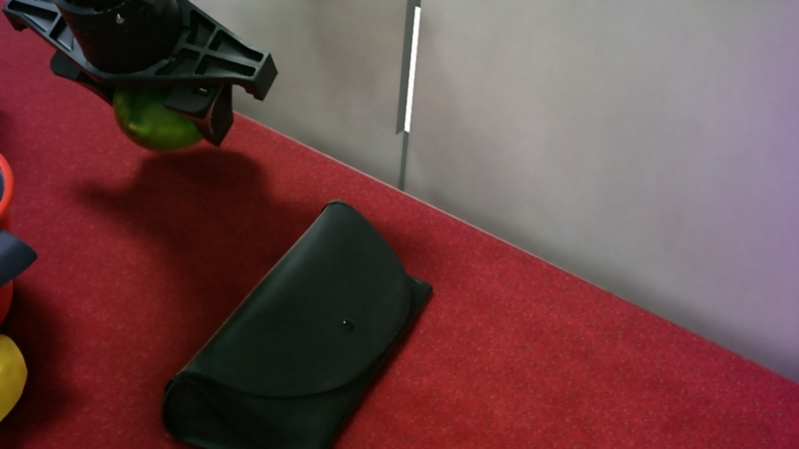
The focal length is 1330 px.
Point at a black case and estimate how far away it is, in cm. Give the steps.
Pixel: (288, 387)
Edges: (241, 302), (355, 403)
Apparent size = √((355 - 241)² + (403 - 302)²) = 152 px
True size ≈ 7.4 cm
Distance = focal length × true size / apparent size = 1330 × 7.4 / 152 = 64.8 cm
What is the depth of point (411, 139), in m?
0.84
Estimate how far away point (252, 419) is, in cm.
60.5
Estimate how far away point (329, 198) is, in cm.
80.3
